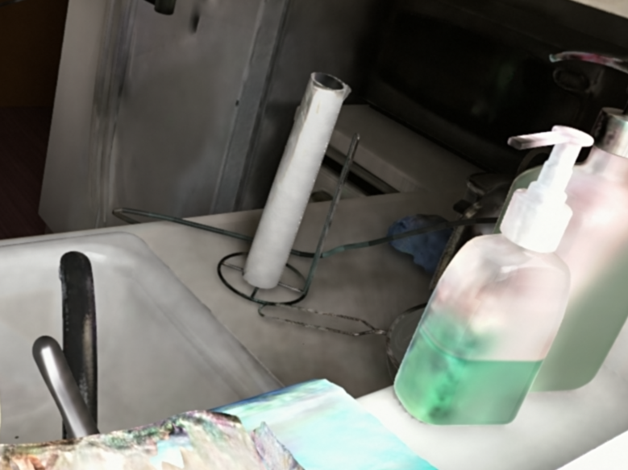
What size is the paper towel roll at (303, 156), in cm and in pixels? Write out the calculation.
Actual size ~ 28.7 cm
Endpoints: (256, 286), (333, 76)
Apparent size = sqrt((333 - 256)**2 + (286 - 76)**2) = 224 px
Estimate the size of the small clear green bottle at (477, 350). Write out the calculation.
Actual size ~ 10.6 cm
Endpoints: (444, 425), (523, 247)
Apparent size = sqrt((523 - 444)**2 + (425 - 247)**2) = 195 px
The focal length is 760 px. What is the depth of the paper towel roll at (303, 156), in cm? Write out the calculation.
Depth = focal length * actual size / apparent size = 760 * 28.7 / 224 = 97.4 cm
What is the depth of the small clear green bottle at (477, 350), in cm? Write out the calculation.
Depth = focal length * actual size / apparent size = 760 * 10.6 / 195 = 41.3 cm
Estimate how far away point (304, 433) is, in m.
0.375
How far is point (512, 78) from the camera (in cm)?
155.0
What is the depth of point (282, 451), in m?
0.320
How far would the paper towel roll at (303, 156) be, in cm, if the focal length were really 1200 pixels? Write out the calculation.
Depth = focal length * actual size / apparent size = 1200 * 28.7 / 224 = 153.8 cm
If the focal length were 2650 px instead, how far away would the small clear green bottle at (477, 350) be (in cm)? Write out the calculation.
Depth = focal length * actual size / apparent size = 2650 * 10.6 / 195 = 144.1 cm
